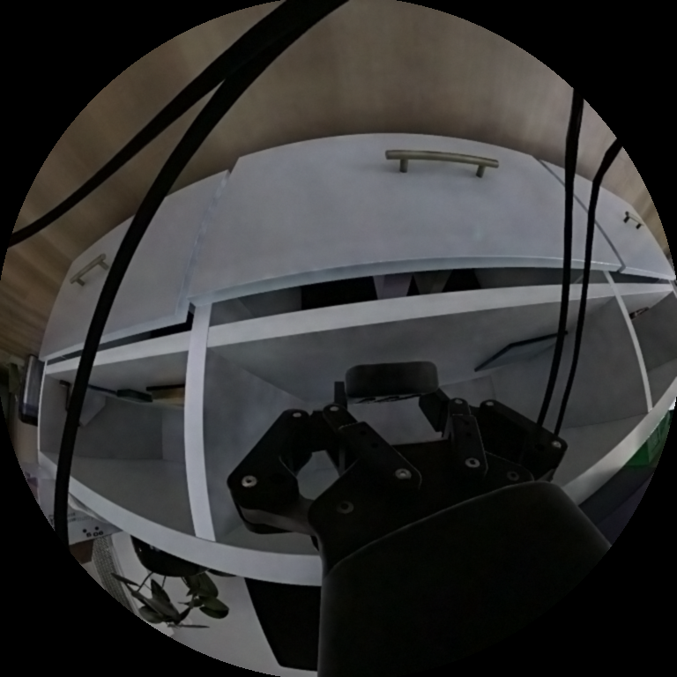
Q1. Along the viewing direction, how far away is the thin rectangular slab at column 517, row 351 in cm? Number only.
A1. 30.8

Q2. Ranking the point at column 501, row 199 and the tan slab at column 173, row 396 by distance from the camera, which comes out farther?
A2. tan slab at column 173, row 396

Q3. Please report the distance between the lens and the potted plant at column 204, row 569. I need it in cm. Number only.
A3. 29.3

